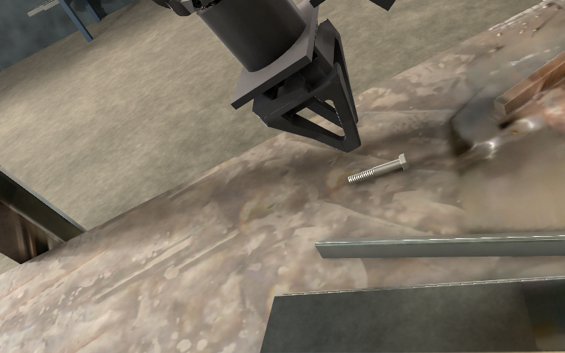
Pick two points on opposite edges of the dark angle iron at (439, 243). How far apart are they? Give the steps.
Actual size ≈ 1.6 cm
Opposite edges: (439, 235), (440, 257)
Apparent size = √((440 − 439)² + (257 − 235)²) = 22 px
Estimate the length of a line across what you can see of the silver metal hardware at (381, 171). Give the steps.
Actual size ≈ 5.4 cm
Opposite edges: (351, 184), (407, 160)
Apparent size = √((407 − 351)² + (184 − 160)²) = 61 px
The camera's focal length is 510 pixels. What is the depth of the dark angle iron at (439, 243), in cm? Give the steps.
Depth = focal length × actual size / apparent size = 510 × 1.6 / 22 = 37.1 cm
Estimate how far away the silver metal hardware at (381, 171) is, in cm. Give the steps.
Depth = focal length × actual size / apparent size = 510 × 5.4 / 61 = 45.1 cm
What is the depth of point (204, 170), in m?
2.36
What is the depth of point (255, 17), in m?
0.33
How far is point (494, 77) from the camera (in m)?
0.49
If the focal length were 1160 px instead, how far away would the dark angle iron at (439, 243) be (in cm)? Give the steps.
Depth = focal length × actual size / apparent size = 1160 × 1.6 / 22 = 84.4 cm
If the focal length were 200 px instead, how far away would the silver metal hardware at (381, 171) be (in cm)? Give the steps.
Depth = focal length × actual size / apparent size = 200 × 5.4 / 61 = 17.7 cm
